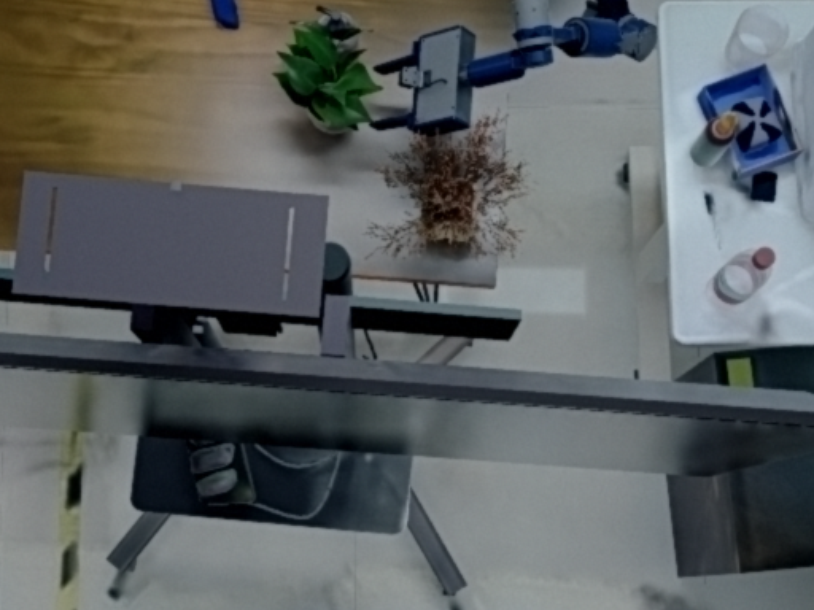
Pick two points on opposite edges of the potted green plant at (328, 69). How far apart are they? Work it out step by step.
Real span ≈ 16.7 cm
Edges: (320, 130), (334, 30)
Apparent span = √((334 - 320)² + (130 - 30)²) = 101 px
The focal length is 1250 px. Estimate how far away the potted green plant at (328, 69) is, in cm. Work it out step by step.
Depth = focal length × real span / apparent span = 1250 × 16.7 / 101 = 206.7 cm
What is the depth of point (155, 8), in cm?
218.6
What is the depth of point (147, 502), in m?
2.22
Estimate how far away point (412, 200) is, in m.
2.17
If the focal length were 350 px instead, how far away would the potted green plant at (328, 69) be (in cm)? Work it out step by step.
Depth = focal length × real span / apparent span = 350 × 16.7 / 101 = 57.9 cm
